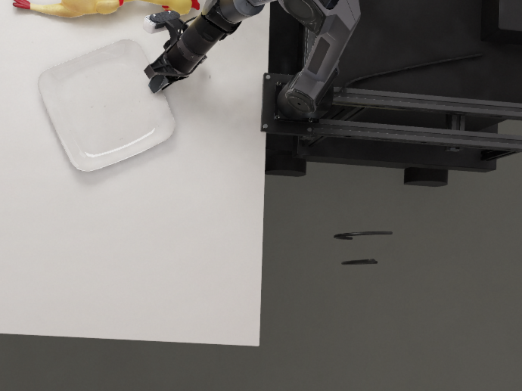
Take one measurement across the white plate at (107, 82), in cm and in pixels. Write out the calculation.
Physical span ≈ 23.1 cm
Opposite edges: (84, 53), (129, 157)
Span in the image = √((129 − 84)² + (157 − 53)²) = 113 px
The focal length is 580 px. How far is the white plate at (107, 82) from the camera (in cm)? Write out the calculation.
Distance = focal length × physical span / span in the image = 580 × 23.1 / 113 = 118.6 cm
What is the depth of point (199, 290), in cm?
118.5
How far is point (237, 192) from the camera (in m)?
1.206
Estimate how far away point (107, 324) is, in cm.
116.4
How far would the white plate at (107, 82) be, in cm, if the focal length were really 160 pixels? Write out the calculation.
Distance = focal length × physical span / span in the image = 160 × 23.1 / 113 = 32.7 cm
